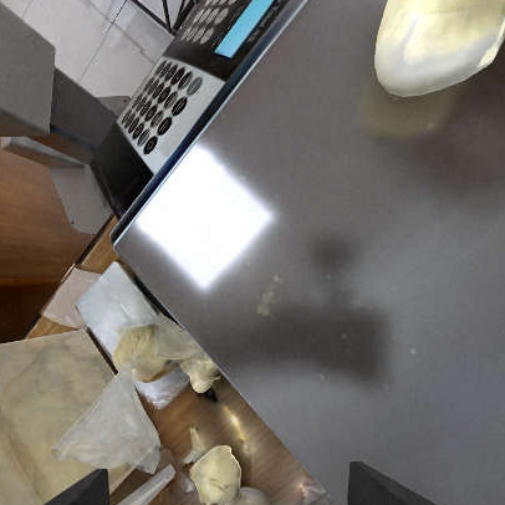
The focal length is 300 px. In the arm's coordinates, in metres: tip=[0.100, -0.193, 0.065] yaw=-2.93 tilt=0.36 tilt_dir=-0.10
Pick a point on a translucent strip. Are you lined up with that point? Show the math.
Translucent strip: at (148, 491)
Spot straight below the gripper: (273, 386)
Offset right in the image ≈ -0.156 m
Offset up in the image ≈ -0.182 m
Image right, in the arm's axes = (cos(yaw), sin(yaw)) = (cos(-2.93), sin(-2.93)) = (-0.978, -0.210)
Image up, in the arm's axes = (-sin(yaw), cos(yaw)) = (0.210, -0.978)
Move = offset right · image right + offset up · image up = -0.156 · (-0.978, -0.210) + (-0.182) · (0.210, -0.978) = (0.114, 0.211) m
Goal = tip + move = (0.100, -0.193) + (0.114, 0.211) = (0.214, 0.018) m
Length of the move = √(0.114² + 0.211²) = 0.240 m
Lined up (within 0.02 m)? 0.240 ≥ 0.02, so no
